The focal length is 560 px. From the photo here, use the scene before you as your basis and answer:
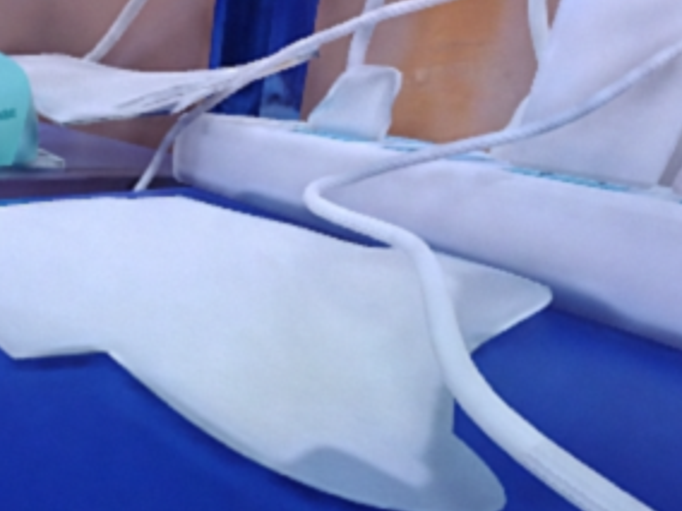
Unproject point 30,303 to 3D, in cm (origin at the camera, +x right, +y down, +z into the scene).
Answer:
(-5.6, 0.8, 8.9)

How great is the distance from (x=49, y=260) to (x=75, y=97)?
0.517ft

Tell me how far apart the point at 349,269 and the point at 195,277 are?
0.041 m

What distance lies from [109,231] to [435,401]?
97mm

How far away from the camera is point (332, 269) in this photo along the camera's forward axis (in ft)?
0.480

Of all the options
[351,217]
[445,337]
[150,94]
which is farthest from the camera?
[150,94]

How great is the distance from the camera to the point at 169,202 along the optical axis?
7.66 inches

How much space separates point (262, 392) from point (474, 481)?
0.099 ft

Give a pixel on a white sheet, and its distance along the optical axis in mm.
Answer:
[327,329], 110 mm

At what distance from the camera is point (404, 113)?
30.6 cm

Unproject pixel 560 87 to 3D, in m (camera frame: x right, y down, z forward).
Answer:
(0.054, -0.042, 0.179)

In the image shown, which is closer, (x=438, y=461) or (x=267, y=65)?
(x=438, y=461)

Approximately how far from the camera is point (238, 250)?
5.93 inches

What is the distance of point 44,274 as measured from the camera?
10.1 centimetres

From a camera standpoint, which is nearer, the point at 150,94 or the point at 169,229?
the point at 169,229

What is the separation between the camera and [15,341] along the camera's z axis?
0.252 ft

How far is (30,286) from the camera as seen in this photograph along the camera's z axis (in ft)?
0.311

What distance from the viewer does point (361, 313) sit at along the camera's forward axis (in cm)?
12.3
